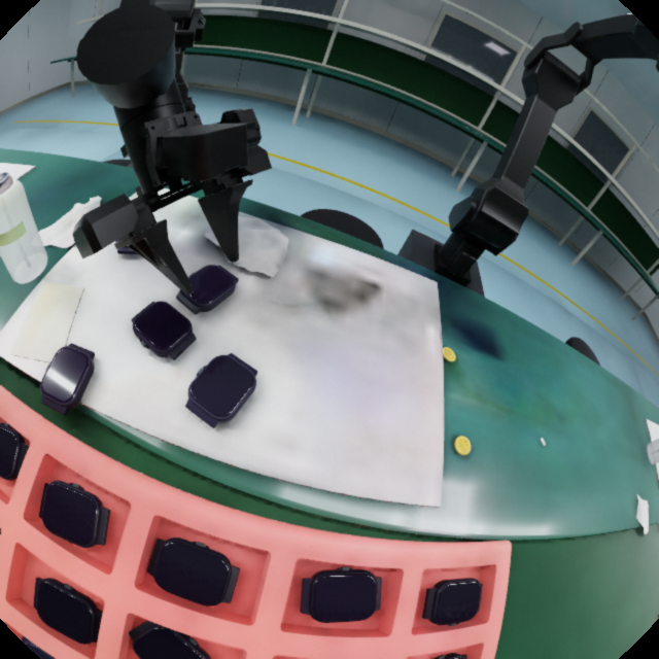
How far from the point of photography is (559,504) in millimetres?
256

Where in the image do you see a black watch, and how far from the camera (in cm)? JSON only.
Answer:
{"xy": [322, 596], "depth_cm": 15.2}

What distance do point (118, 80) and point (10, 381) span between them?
28.6 centimetres

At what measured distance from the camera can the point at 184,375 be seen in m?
0.23

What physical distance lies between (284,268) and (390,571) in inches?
12.69

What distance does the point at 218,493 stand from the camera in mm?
202

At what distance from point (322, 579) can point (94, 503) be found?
0.17m

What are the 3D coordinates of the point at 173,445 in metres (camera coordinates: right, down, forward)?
(-0.121, 0.090, 0.201)

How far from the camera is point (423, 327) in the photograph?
34.8cm

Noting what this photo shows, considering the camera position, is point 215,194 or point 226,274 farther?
point 226,274

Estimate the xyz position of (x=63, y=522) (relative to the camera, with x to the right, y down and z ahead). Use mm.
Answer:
(-188, 136, 122)

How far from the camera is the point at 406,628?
0.14 meters

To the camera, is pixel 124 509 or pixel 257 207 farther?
pixel 257 207

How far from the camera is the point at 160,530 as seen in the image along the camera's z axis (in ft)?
0.52

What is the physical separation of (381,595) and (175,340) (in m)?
0.27

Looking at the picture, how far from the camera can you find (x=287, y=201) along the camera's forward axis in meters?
1.78

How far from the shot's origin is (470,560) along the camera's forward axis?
0.18m

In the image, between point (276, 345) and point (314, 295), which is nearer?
point (276, 345)
